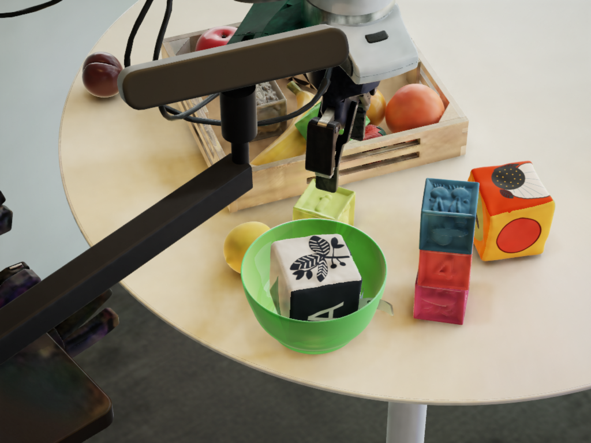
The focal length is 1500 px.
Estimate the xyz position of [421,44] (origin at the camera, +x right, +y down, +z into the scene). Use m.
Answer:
(0.166, -0.233, 1.966)

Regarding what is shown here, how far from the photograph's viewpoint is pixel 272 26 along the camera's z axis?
1.414 meters

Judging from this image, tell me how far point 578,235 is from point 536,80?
0.938 ft

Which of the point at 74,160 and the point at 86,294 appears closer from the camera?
the point at 86,294

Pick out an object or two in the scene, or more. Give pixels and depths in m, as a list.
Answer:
- red block (453, 274): 1.554 m
- magenta block (445, 300): 1.581 m
- dark plum (94, 79): 1.854 m
- small blue block (449, 201): 1.514 m

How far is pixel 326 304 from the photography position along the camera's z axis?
5.006ft

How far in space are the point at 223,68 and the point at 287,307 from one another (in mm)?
460

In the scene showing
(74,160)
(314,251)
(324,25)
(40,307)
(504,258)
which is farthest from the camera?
(74,160)

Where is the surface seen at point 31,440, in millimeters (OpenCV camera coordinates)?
(-271, 225, 1537)

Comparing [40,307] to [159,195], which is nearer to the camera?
[40,307]

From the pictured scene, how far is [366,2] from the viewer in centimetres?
135.5

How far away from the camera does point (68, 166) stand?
1794mm

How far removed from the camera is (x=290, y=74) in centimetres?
112.4

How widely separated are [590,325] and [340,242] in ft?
0.936

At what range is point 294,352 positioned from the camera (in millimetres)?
1575

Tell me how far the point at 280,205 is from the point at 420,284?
0.797 feet

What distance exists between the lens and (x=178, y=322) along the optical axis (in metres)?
1.608

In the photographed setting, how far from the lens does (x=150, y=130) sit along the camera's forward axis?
1.841 m
